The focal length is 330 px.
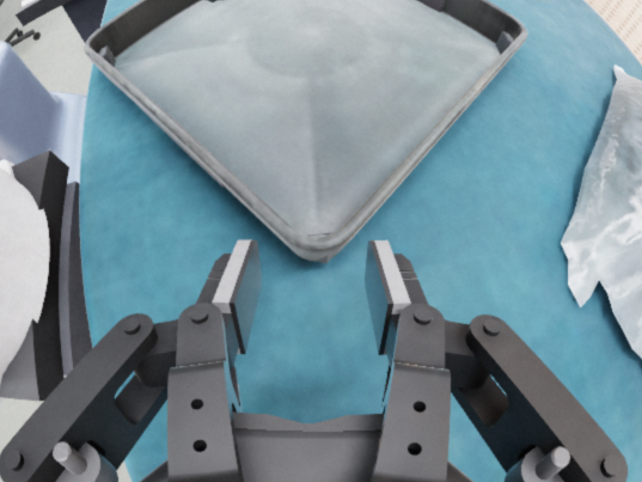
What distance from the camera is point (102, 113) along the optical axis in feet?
0.71

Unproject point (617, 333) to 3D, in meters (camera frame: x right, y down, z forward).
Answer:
(0.220, 0.069, 0.170)

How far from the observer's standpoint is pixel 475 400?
0.259ft

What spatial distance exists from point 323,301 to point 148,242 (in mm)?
112

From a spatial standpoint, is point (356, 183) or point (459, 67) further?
point (459, 67)

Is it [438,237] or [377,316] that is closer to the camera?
[377,316]

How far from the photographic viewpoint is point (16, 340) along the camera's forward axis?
133 millimetres

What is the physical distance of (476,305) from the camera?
17.7 centimetres

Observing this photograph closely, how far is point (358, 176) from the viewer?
0.20 m

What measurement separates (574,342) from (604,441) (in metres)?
0.17

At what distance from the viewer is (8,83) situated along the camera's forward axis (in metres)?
0.27

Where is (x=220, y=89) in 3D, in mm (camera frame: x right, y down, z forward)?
(-73, -111, 218)

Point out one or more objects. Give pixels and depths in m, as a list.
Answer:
- black tray [300, 89]: 0.218 m

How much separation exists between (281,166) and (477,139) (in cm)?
14.0

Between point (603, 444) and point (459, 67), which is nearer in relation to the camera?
point (603, 444)

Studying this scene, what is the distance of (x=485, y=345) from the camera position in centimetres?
7.3

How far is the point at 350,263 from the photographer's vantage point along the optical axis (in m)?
0.18

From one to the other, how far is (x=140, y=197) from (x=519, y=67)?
0.34m
